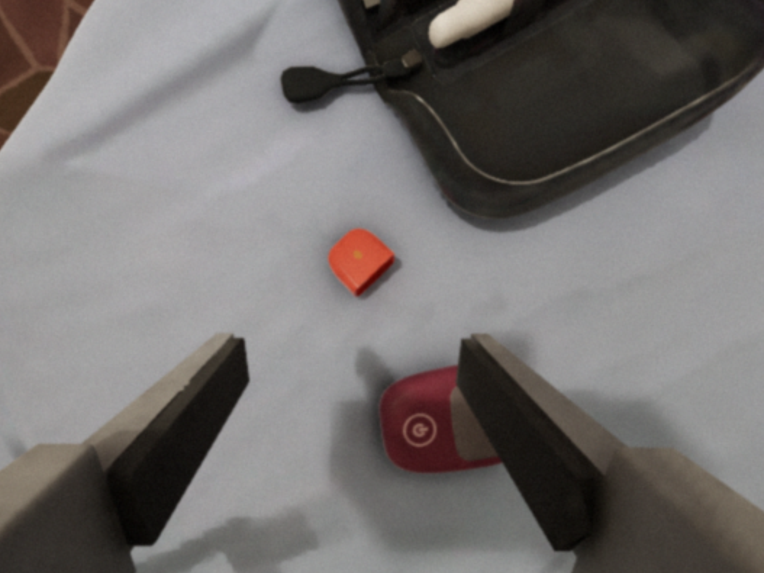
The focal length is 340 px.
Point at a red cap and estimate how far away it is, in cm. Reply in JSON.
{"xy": [361, 251], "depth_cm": 16.3}
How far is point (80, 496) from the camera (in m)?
0.04
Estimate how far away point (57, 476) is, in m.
0.03
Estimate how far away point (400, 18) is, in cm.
17.2
